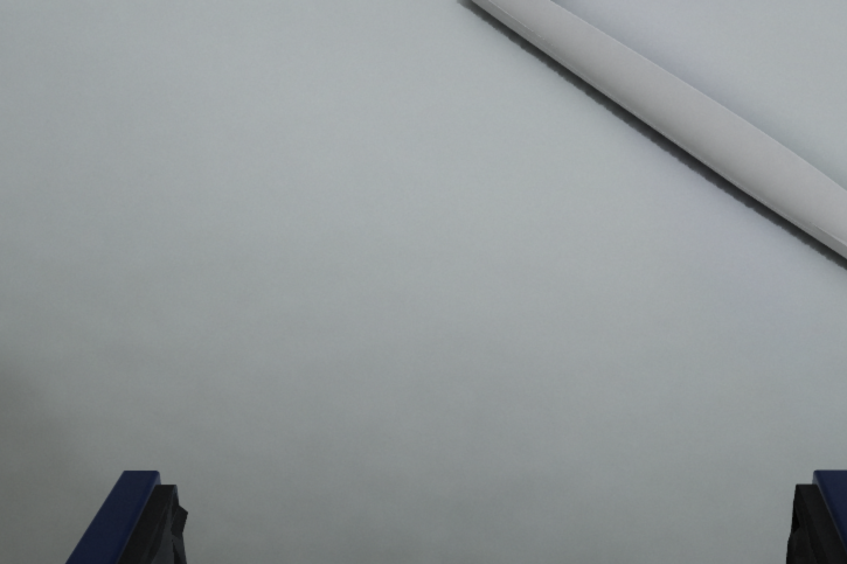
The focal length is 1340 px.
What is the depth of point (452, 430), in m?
0.256
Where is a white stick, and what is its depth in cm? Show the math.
Pixel: (800, 202)
Edge pixels: (688, 152), (720, 104)
Apparent size = sqrt((720 - 688)**2 + (152 - 104)**2) = 58 px
Real size ~ 1.2 cm
Distance from the camera = focal length * real size / apparent size = 1340 * 1.2 / 58 = 27.7 cm
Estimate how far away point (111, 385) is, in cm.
25.1
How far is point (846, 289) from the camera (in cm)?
27.4
